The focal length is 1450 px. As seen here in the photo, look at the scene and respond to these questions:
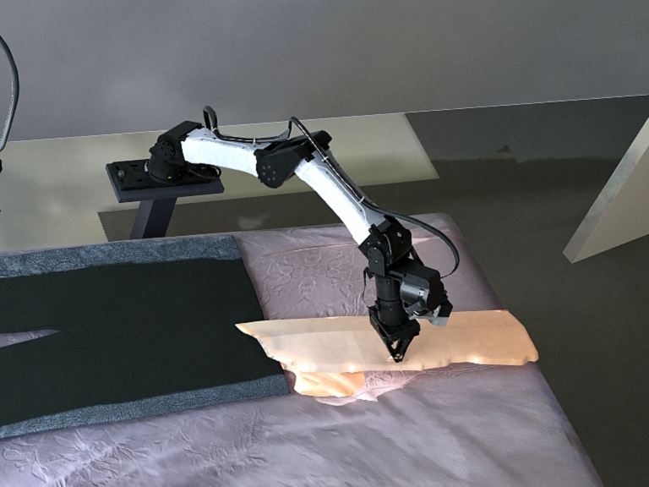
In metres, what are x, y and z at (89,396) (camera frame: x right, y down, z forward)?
(-0.409, 0.265, 2.517)

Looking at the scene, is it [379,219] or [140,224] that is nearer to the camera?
[379,219]

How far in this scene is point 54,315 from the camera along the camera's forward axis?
2593 millimetres

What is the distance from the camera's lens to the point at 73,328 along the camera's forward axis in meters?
2.592

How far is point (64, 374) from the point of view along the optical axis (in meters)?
2.527

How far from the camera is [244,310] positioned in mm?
2752

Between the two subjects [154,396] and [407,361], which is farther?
[407,361]

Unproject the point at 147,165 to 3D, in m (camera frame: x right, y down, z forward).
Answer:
(-0.353, -0.156, 2.885)

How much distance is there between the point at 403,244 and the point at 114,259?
555 mm

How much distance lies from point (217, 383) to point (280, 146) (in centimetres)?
44.7

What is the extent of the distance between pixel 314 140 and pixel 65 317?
549 millimetres

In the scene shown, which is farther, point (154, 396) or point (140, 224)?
point (140, 224)

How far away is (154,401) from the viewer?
100.66 inches

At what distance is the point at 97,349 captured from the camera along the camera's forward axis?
8.474 feet

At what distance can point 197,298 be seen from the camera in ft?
8.962

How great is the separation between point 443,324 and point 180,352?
49.2cm

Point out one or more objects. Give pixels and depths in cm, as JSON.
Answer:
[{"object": "pale orange cloth", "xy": [351, 348], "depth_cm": 270.8}, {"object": "black pants", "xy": [178, 336], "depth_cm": 266.2}]

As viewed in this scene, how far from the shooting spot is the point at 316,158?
101.64 inches
